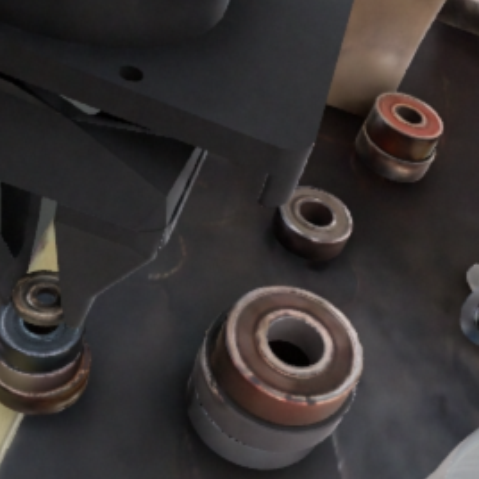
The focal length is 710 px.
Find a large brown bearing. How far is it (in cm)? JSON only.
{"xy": [265, 385], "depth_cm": 21.1}
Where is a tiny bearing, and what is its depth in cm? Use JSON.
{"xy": [50, 285], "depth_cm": 20.2}
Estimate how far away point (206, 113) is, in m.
0.113
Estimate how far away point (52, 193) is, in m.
0.127
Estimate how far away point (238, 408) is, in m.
0.219
